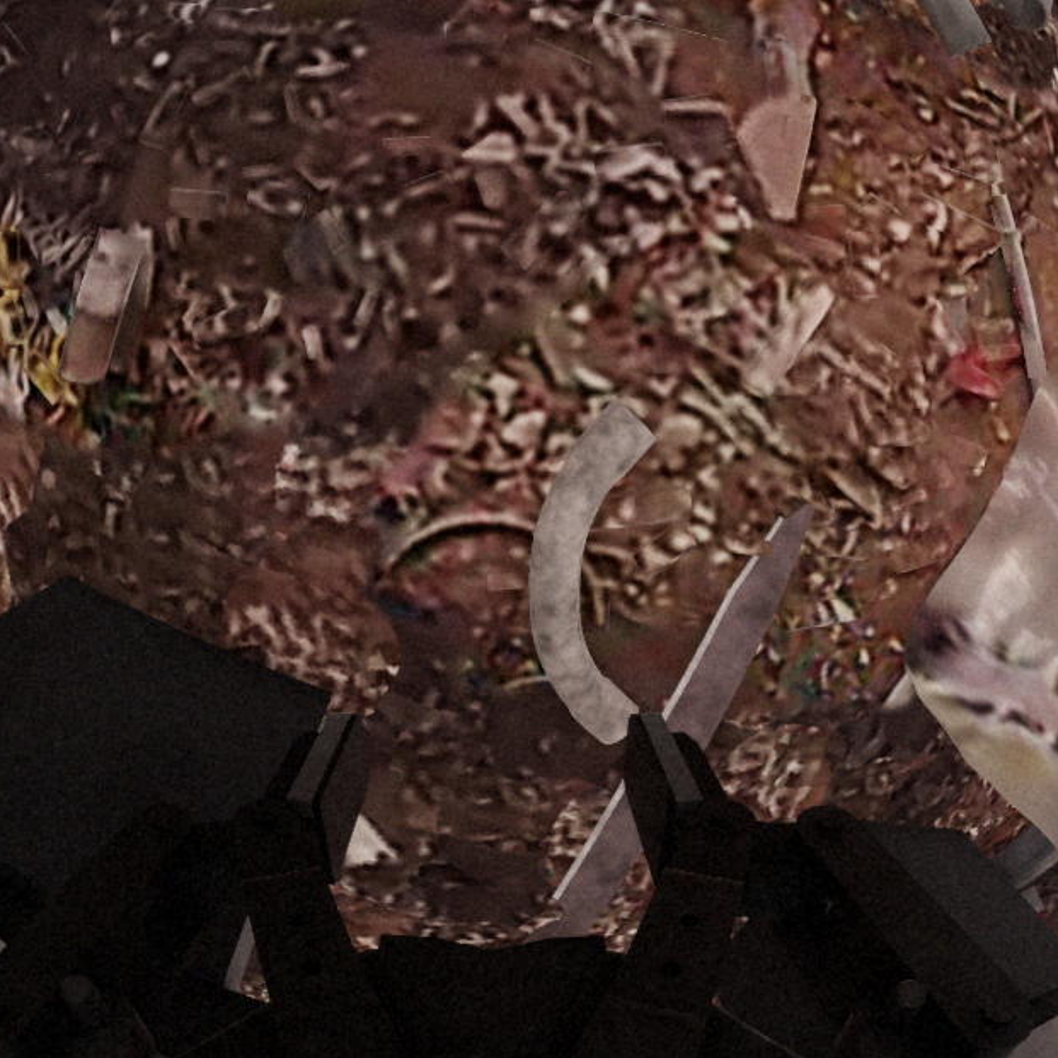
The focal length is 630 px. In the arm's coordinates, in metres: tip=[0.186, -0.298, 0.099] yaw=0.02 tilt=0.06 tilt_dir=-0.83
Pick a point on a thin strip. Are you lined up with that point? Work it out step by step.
Thin strip: pixel (1002, 213)
Spot straight below the gripper: (486, 578)
Offset right in the image ≈ 0.253 m
Offset up in the image ≈ 0.176 m
Image right, in the arm's axes = (cos(yaw), sin(yaw)) = (cos(0.02), sin(0.02)) = (1.000, 0.020)
Image up, in the arm's axes = (-sin(yaw), cos(yaw)) = (-0.020, 1.000)
Move = offset right · image right + offset up · image up = 0.253 · (1.000, 0.020) + 0.176 · (-0.020, 1.000) = (0.249, 0.181) m
Target = tip + move = (0.186, -0.298) + (0.249, 0.181) = (0.435, -0.117) m
Distance to move = √(0.249² + 0.181²) = 0.308 m
Lined up (within 0.02 m)? 0.308 ≥ 0.02, so no
